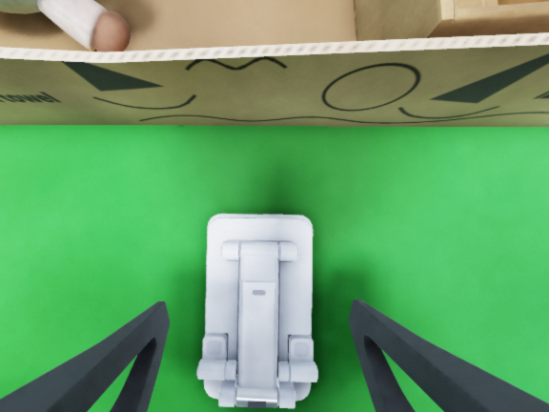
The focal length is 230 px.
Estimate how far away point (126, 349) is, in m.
0.07
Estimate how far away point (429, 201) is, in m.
0.15
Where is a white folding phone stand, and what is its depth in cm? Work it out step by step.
Location: (262, 281)
Edges: (257, 213), (257, 407)
Span in pixels = 407 - 213 = 194 px
Real span ≈ 10.9 cm
Distance from the camera = focal length * real span / span in pixels = 230 * 10.9 / 194 = 12.9 cm
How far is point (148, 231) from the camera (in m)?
0.15
